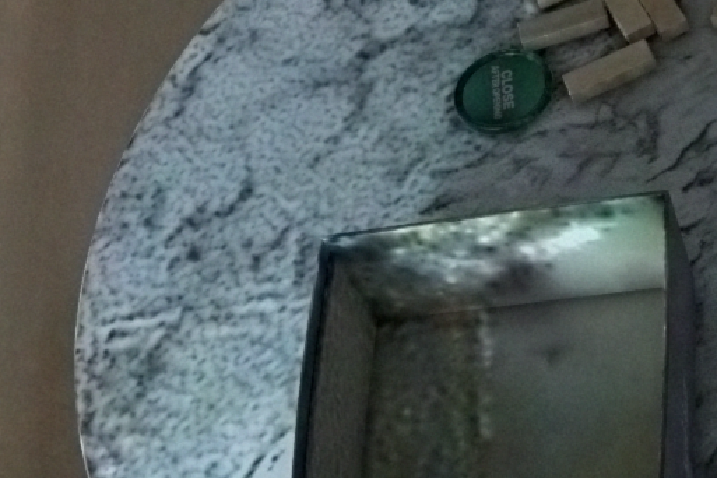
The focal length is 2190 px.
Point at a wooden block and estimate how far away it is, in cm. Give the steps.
Location: (591, 80)
Opposite edges: (567, 90), (651, 53)
Span in pixels = √((651 − 567)² + (90 − 53)²) = 92 px
True span ≈ 7.6 cm
Distance from the camera = focal length × true span ÷ span in pixels = 2190 × 7.6 ÷ 92 = 180.9 cm
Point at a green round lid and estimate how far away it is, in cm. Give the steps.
Location: (482, 106)
Opposite edges: (457, 114), (549, 68)
Span in pixels = √((549 − 457)² + (114 − 68)²) = 103 px
True span ≈ 8.6 cm
Distance from the camera = focal length × true span ÷ span in pixels = 2190 × 8.6 ÷ 103 = 182.9 cm
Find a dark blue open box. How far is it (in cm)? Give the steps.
Location: (533, 413)
Opposite edges: (295, 430), (695, 417)
Span in pixels = √((695 − 295)² + (430 − 417)²) = 400 px
True span ≈ 29.1 cm
Distance from the camera = focal length × true span ÷ span in pixels = 2190 × 29.1 ÷ 400 = 159.3 cm
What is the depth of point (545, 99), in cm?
183.1
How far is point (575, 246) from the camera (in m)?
1.66
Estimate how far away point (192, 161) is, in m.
1.93
